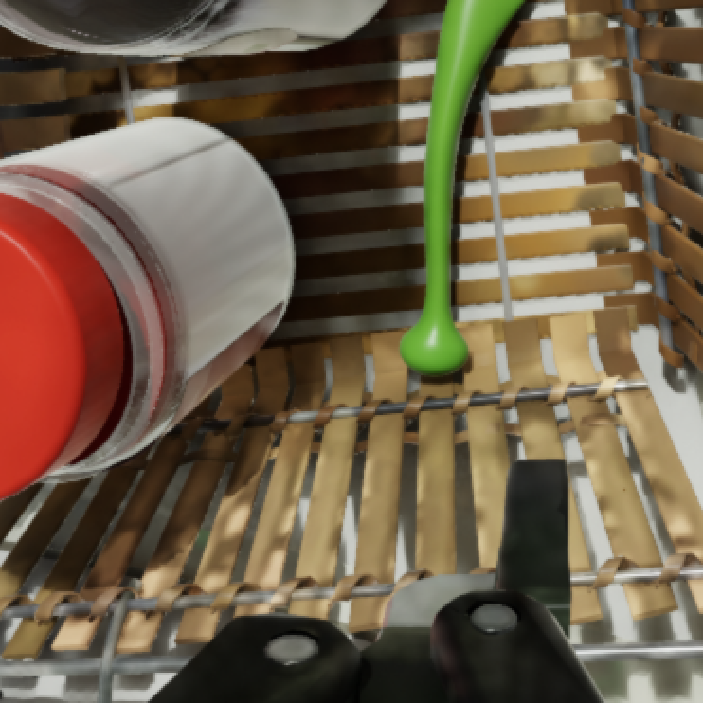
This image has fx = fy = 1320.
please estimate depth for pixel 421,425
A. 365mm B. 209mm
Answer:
A. 365mm
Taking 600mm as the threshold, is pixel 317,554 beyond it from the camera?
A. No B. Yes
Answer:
A. No
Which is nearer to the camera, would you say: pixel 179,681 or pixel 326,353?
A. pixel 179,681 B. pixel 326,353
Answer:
A. pixel 179,681
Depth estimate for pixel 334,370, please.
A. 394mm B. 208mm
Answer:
A. 394mm
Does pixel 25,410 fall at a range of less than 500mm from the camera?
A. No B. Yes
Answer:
B. Yes
